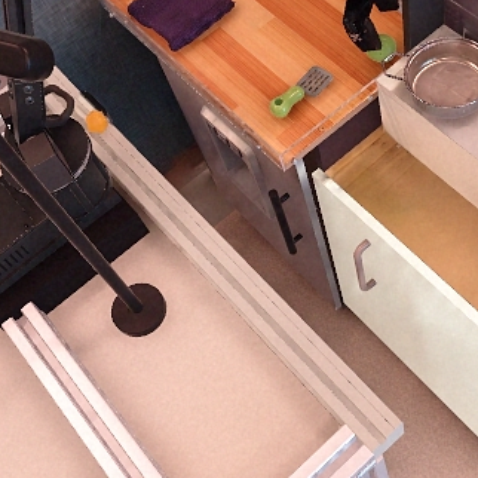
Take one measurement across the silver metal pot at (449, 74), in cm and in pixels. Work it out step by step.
Actual size ≈ 9.8 cm
Edge pixels: (417, 105), (477, 43)
Size in pixels = √((477 − 417)² + (105 − 43)²) = 86 px
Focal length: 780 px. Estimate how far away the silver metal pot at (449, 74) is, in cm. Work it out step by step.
Depth = focal length × actual size ÷ size in pixels = 780 × 9.8 ÷ 86 = 88.9 cm
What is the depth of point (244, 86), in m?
0.94
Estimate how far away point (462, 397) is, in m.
1.08
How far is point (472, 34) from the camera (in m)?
0.88
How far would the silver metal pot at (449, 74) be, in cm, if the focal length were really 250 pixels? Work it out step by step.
Depth = focal length × actual size ÷ size in pixels = 250 × 9.8 ÷ 86 = 28.5 cm
